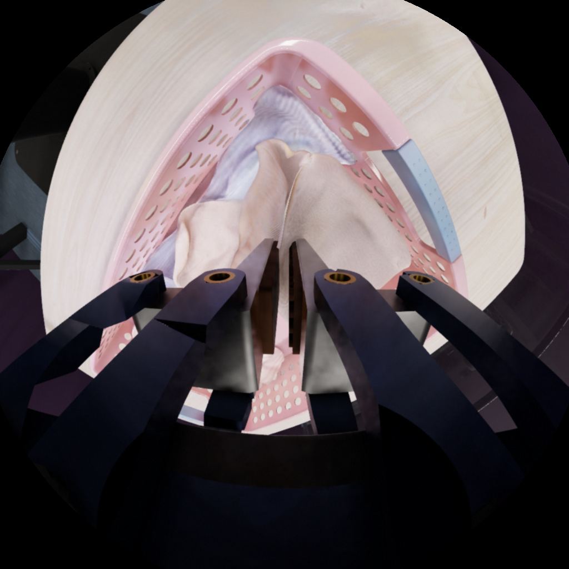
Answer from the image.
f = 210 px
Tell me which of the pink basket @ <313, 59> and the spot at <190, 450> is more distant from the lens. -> The pink basket @ <313, 59>
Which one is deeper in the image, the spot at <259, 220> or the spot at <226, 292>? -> The spot at <259, 220>
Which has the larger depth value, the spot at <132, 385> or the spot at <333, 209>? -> The spot at <333, 209>
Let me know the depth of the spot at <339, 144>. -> Roughly 10 centimetres
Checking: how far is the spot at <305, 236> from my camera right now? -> Roughly 10 centimetres
